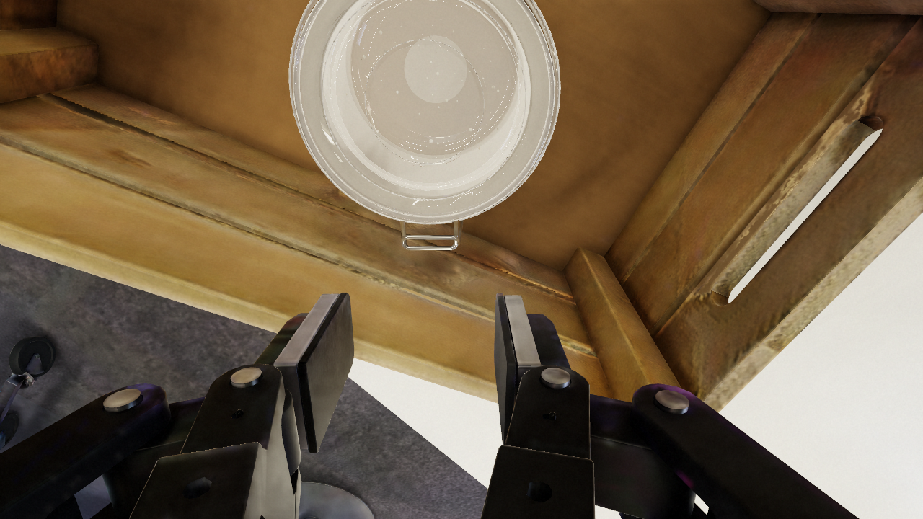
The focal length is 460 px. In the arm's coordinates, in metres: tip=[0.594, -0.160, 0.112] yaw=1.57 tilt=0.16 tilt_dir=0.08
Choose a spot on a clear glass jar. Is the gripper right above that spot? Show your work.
Clear glass jar: at (381, 80)
Where the gripper would land: (439, 158)
Offset right in the picture ≈ -0.016 m
Offset up in the picture ≈ 0.057 m
Picture right, in the arm's axes = (cos(yaw), sin(yaw)) = (cos(1.57), sin(1.57)) = (0.001, 1.000)
Picture up, in the arm's axes = (-sin(yaw), cos(yaw)) = (-1.000, 0.001)
Move = offset right * picture right + offset up * picture up = -0.016 * (0.001, 1.000) + 0.057 * (-1.000, 0.001) = (-0.057, -0.016) m
Goal = tip + move = (0.594, -0.160) + (-0.057, -0.016) = (0.537, -0.176) m
Length of the move = sqrt((-0.057)^2 + (-0.016)^2) = 0.059 m
Lined up (within 0.02 m)? 0.059 >= 0.02, so no
